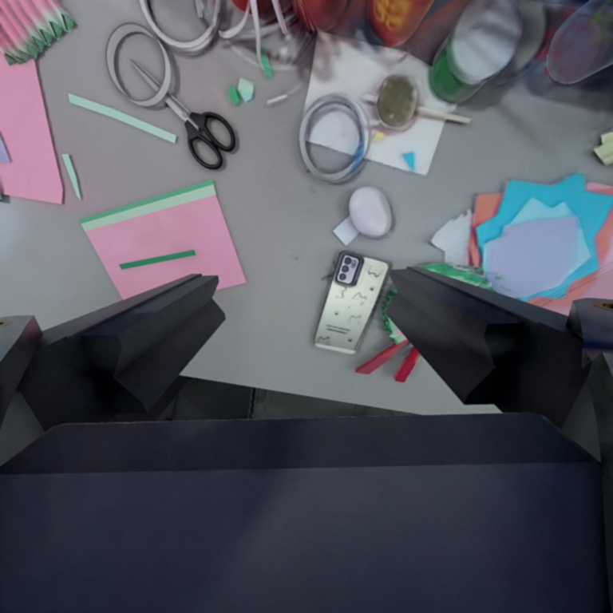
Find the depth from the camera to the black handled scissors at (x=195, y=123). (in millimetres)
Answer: 278 millimetres or so.
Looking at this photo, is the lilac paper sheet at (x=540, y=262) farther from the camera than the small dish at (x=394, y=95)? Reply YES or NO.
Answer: YES.
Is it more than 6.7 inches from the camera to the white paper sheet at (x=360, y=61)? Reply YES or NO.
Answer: YES.
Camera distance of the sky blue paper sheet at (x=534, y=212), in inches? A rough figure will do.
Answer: Close to 12 inches.
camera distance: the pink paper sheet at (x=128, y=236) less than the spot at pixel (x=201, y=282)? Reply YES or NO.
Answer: NO.
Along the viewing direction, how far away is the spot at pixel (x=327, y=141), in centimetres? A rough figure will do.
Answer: I'd estimate 29 centimetres.
